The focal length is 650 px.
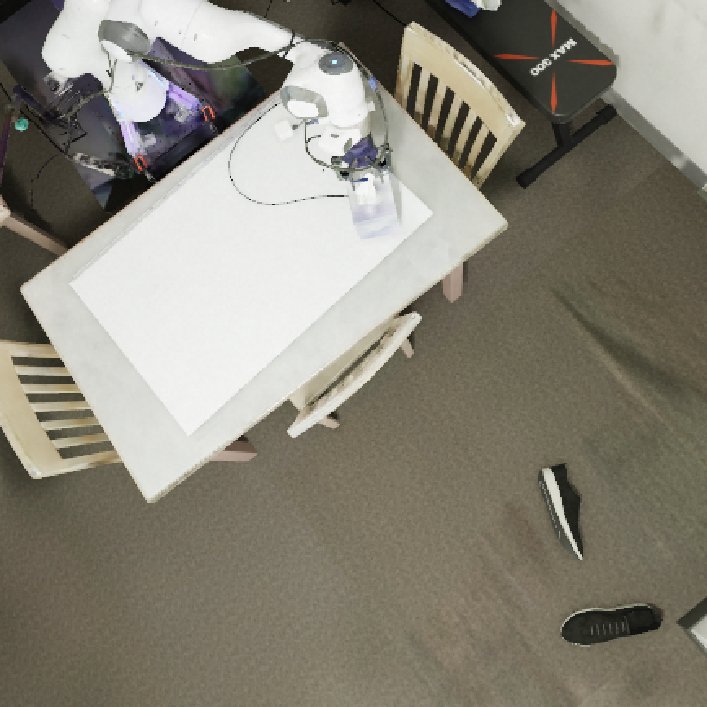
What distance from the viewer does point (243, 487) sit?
96.93 inches

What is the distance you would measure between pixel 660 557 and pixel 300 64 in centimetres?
193.0

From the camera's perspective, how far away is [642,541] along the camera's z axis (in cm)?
222.5

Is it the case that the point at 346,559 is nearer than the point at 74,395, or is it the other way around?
the point at 346,559

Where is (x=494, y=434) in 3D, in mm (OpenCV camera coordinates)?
(507, 286, 2356)

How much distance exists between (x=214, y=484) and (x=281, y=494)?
0.864 feet

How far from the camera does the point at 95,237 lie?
1.886 meters

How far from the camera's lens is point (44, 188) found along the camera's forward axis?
282.6 cm

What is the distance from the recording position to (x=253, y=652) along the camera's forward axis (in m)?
2.357

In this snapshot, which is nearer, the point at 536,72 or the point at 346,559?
the point at 536,72

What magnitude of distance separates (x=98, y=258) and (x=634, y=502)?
75.22 inches

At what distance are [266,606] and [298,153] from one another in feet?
5.198

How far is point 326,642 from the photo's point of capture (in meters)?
2.325

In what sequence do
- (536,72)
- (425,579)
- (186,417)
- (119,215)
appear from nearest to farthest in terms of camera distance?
(186,417), (119,215), (536,72), (425,579)

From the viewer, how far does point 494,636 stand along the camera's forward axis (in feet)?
7.372

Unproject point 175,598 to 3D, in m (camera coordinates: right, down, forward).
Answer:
(-0.655, 0.893, 2.431)

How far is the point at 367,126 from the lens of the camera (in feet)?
4.488
